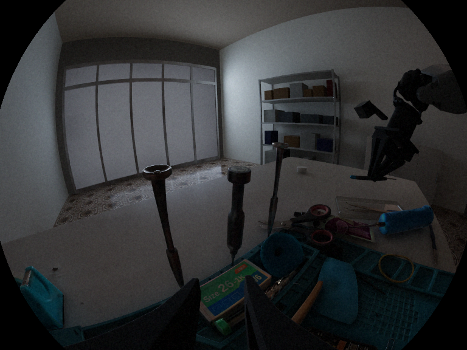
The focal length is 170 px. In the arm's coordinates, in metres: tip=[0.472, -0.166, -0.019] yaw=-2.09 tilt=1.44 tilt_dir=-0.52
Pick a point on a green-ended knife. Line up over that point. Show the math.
Green-ended knife: at (227, 324)
Going straight down, the gripper lands at: (228, 323)
Gap right in the image ≈ 0.000 m
Gap up in the image ≈ -0.001 m
Image right, in the arm's axes = (cos(yaw), sin(yaw)) = (cos(-2.09), sin(-2.09)) = (-0.496, -0.868)
Image up, in the arm's axes = (-sin(yaw), cos(yaw)) = (0.868, -0.496)
Move = gap right × image right + gap up × image up = 0.000 × (-0.496, -0.868) + (-0.001) × (0.868, -0.496) = (-0.001, 0.000) m
Target = tip + move = (0.472, -0.166) + (-0.001, 0.000) = (0.471, -0.166) m
Length of the move = √((-0.001)² + 0.000²) = 0.001 m
Lined up before moving (within 0.02 m)? 0.001 < 0.02, so yes
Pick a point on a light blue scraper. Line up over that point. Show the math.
Light blue scraper: at (332, 296)
Going straight down, the gripper lands at: (228, 323)
Gap right in the image ≈ 0.096 m
Gap up in the image ≈ 0.016 m
Image right, in the arm's axes = (cos(yaw), sin(yaw)) = (cos(-2.09), sin(-2.09)) = (-0.496, -0.868)
Image up, in the arm's axes = (-sin(yaw), cos(yaw)) = (0.868, -0.496)
Move = gap right × image right + gap up × image up = 0.096 × (-0.496, -0.868) + 0.016 × (0.868, -0.496) = (-0.034, -0.091) m
Target = tip + move = (0.472, -0.166) + (-0.034, -0.091) = (0.438, -0.257) m
Length of the move = √((-0.034)² + (-0.091)²) = 0.097 m
Lined up before moving (within 0.02 m)? 0.097 ≥ 0.02, so no
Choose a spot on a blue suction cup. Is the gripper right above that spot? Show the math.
Blue suction cup: at (286, 257)
Going straight down, the gripper lands at: (228, 323)
Gap right in the image ≈ 0.064 m
Gap up in the image ≈ 0.079 m
Image right, in the arm's axes = (cos(yaw), sin(yaw)) = (cos(-2.09), sin(-2.09)) = (-0.496, -0.868)
Image up, in the arm's axes = (-sin(yaw), cos(yaw)) = (0.868, -0.496)
Move = gap right × image right + gap up × image up = 0.064 × (-0.496, -0.868) + 0.079 × (0.868, -0.496) = (0.037, -0.095) m
Target = tip + move = (0.472, -0.166) + (0.037, -0.095) = (0.509, -0.261) m
Length of the move = √(0.037² + (-0.095)²) = 0.102 m
Lined up (within 0.02 m)? 0.102 ≥ 0.02, so no
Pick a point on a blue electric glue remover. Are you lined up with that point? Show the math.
Blue electric glue remover: at (413, 218)
Going straight down, the gripper lands at: (228, 323)
Gap right in the image ≈ 0.293 m
Gap up in the image ≈ 0.066 m
Image right, in the arm's axes = (cos(yaw), sin(yaw)) = (cos(-2.09), sin(-2.09)) = (-0.496, -0.868)
Image up, in the arm's axes = (-sin(yaw), cos(yaw)) = (0.868, -0.496)
Move = gap right × image right + gap up × image up = 0.293 × (-0.496, -0.868) + 0.066 × (0.868, -0.496) = (-0.088, -0.287) m
Target = tip + move = (0.472, -0.166) + (-0.088, -0.287) = (0.384, -0.453) m
Length of the move = √((-0.088)² + (-0.287)²) = 0.300 m
Lined up (within 0.02 m)? 0.300 ≥ 0.02, so no
